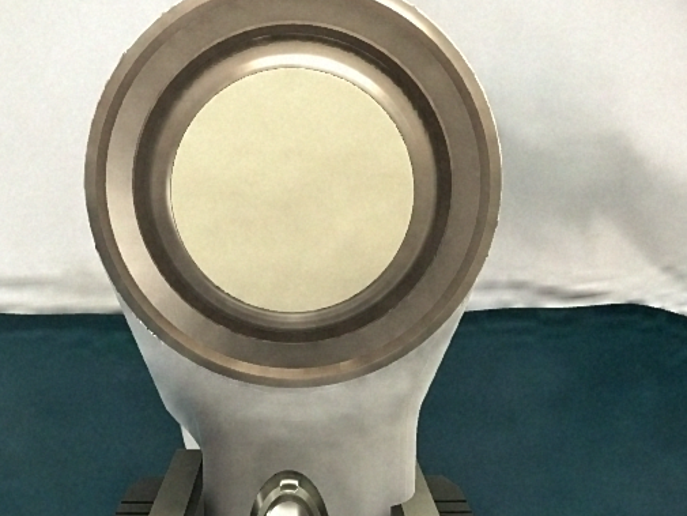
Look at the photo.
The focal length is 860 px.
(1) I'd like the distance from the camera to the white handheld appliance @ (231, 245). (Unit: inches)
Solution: 4.0 in.
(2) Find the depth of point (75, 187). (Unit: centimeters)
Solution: 24.8 cm.
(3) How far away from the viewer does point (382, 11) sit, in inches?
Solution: 4.3 in.
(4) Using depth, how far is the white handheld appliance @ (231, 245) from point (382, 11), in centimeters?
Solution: 3.6 cm.
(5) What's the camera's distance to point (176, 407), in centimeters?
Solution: 14.4 cm.
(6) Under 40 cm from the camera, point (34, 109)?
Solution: Yes.
